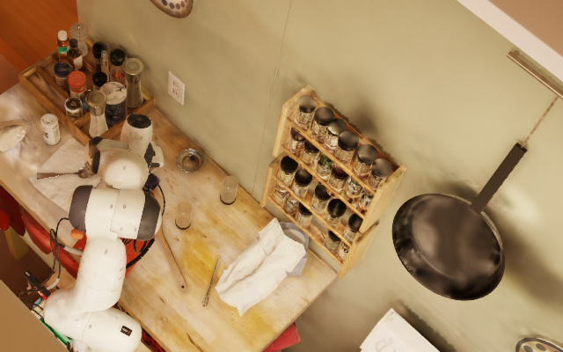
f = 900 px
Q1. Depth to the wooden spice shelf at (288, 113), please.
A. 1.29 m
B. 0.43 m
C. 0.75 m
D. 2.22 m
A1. D

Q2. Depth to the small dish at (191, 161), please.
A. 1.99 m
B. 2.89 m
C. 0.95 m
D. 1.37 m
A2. B

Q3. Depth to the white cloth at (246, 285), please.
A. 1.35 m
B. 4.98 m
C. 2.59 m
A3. C

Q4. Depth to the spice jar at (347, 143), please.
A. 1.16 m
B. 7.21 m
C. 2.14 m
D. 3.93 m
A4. C

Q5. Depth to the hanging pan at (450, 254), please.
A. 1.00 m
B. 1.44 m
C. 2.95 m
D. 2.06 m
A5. D

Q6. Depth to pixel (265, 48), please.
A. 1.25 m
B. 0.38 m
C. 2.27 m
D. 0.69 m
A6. C

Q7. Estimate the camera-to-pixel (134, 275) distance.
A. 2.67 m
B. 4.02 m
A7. A

